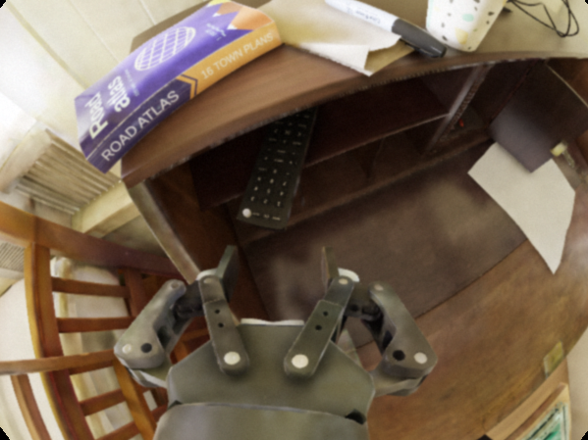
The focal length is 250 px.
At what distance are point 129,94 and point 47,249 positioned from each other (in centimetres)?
56.0

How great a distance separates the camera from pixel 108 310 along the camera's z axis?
22.67 inches

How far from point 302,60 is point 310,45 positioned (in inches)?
0.59

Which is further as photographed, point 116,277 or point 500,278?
point 116,277

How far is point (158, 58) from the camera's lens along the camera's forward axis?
0.160m

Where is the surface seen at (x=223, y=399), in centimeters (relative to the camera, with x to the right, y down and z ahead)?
(-2.5, 6.4, 7.1)

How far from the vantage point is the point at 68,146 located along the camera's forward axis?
40.3 cm

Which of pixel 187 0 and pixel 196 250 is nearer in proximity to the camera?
pixel 196 250

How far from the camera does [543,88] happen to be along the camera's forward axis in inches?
8.75

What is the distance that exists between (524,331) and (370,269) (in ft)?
1.181

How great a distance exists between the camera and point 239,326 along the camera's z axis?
10.5cm

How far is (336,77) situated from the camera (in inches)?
6.49

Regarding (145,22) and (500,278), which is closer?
(145,22)

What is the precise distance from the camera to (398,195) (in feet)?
1.299

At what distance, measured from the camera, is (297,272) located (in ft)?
1.247

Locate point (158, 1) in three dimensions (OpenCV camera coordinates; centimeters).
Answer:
(-19.8, -31.7, 22.4)

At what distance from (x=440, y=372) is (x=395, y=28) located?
0.472 metres

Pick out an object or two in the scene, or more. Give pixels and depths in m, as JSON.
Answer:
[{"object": "black remote", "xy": [272, 166], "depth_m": 0.252}, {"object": "paperback book", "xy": [165, 56], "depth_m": 0.159}, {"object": "white marker", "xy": [349, 6], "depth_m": 0.175}, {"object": "white paper sheet", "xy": [506, 176], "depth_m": 0.378}]
